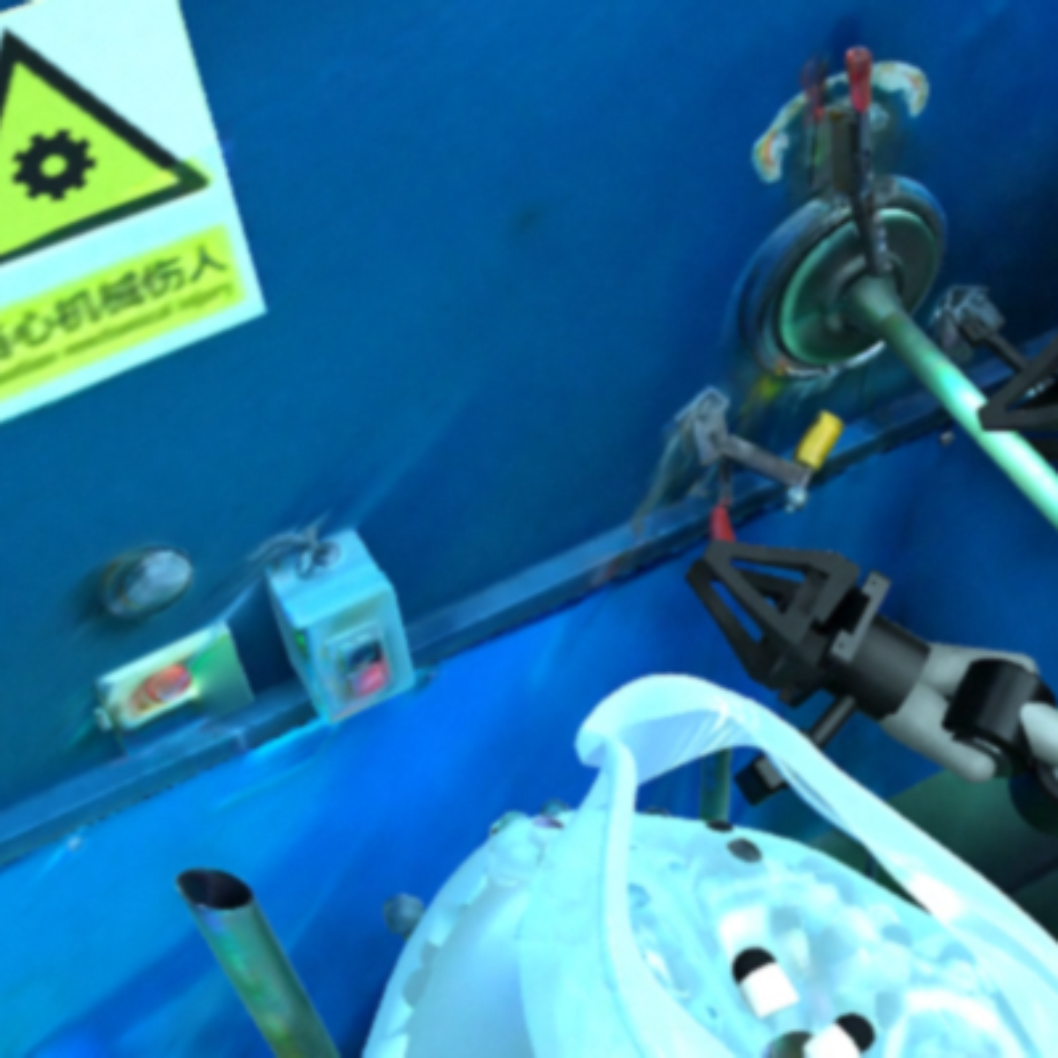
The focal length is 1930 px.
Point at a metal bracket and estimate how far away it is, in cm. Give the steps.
Location: (839, 144)
Endpoints: (842, 98), (842, 193)
Apparent size = 193 − 98 = 95 px
True size ≈ 5.3 cm
Distance = focal length × true size / apparent size = 1930 × 5.3 / 95 = 107.7 cm
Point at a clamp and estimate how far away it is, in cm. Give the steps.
Location: (694, 413)
Endpoints: (699, 464), (703, 388)
Apparent size = √((703 − 699)² + (464 − 388)²) = 76 px
True size ≈ 4.7 cm
Distance = focal length × true size / apparent size = 1930 × 4.7 / 76 = 119.4 cm
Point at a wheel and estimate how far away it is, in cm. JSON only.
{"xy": [802, 244], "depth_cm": 112.5}
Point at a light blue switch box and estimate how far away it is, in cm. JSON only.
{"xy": [331, 577], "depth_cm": 108.5}
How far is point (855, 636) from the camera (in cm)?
110.8
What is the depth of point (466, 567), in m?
1.19
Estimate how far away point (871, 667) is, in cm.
113.3
